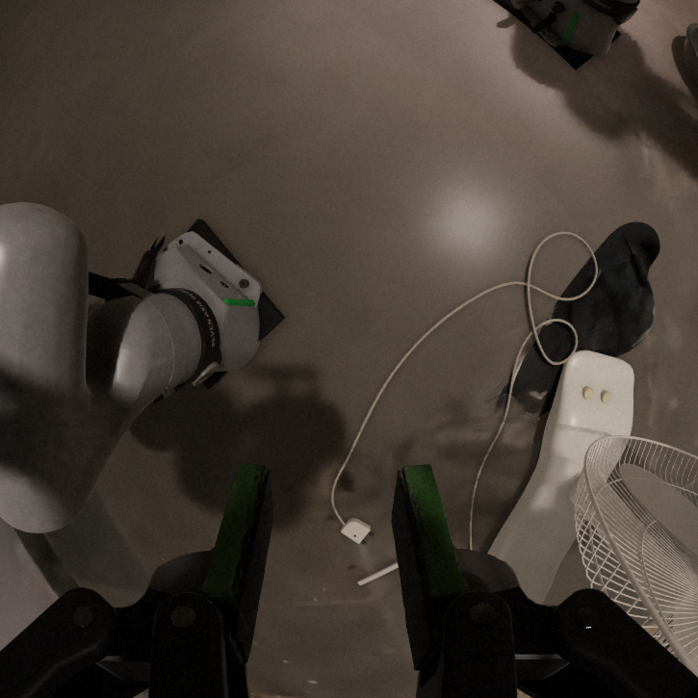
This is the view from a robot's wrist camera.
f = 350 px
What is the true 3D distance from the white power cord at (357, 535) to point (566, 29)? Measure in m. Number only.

0.896

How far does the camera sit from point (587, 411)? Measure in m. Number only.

0.408

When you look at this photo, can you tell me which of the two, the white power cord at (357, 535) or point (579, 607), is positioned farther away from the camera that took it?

white power cord at (357, 535)

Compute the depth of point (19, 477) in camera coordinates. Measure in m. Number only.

0.149

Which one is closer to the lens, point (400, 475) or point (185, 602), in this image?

point (185, 602)

